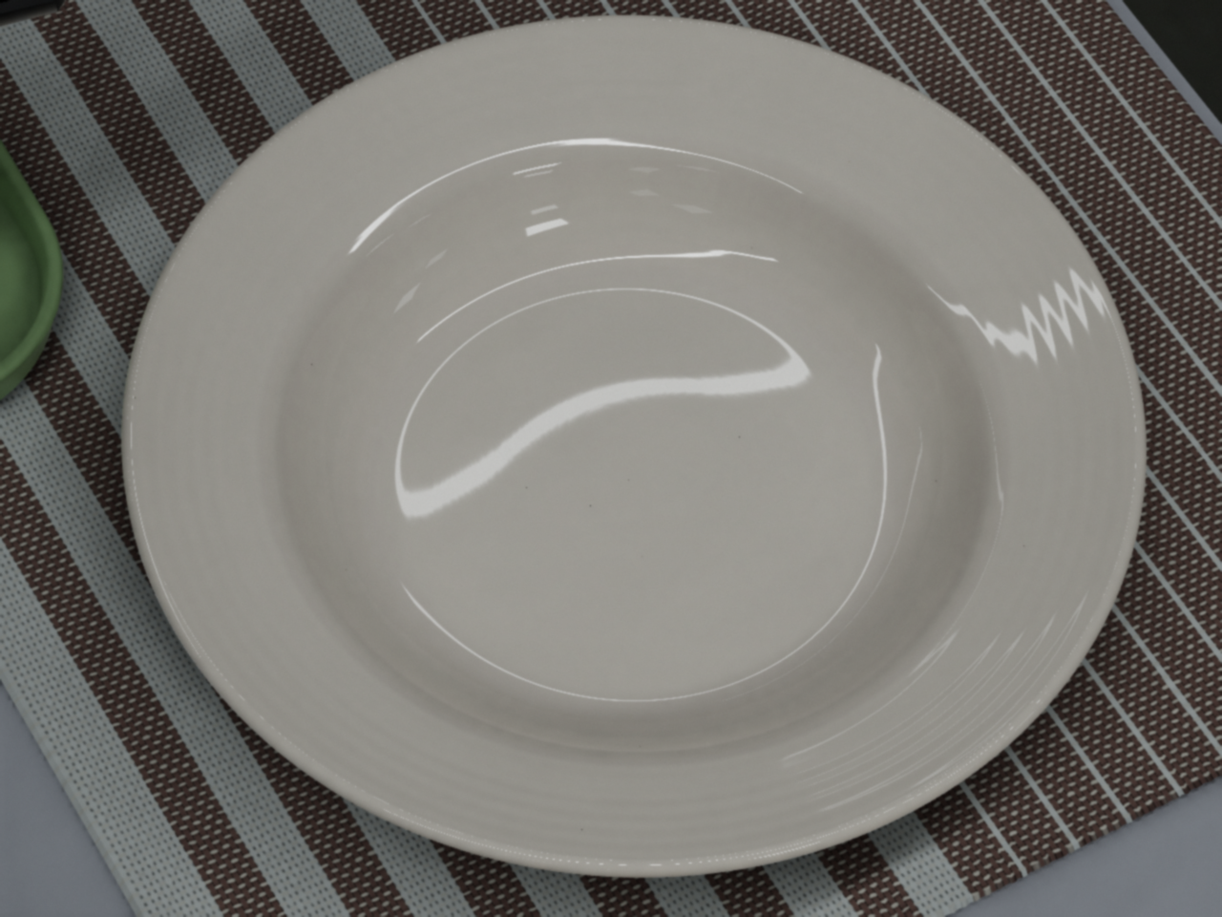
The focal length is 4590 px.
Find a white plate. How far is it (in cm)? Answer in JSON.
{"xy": [793, 417], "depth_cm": 99.2}
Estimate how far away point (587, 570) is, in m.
0.969
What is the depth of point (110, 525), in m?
0.987
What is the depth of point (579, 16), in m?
1.064
